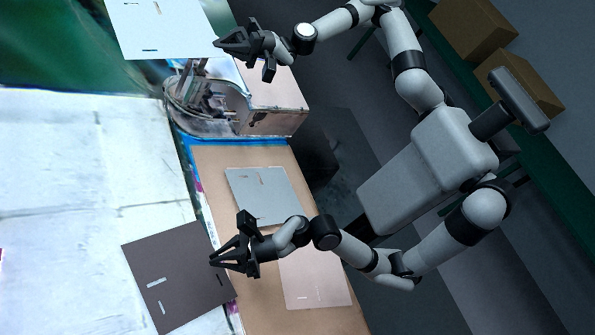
Verify: the light grey plate at pixel (152,30) has smaller depth from the camera than pixel (221,6).
Yes

Verify: pixel (165,99) has smaller depth from the camera than pixel (353,219).
Yes

Verify: pixel (15,83) has smaller depth from the camera than pixel (290,152).
Yes

Verify: pixel (146,20) has smaller depth from the camera than pixel (396,329).
Yes

Measure pixel (15,83) to pixel (353,219), straight line. Measure in inches.
About 72.9 inches apart.

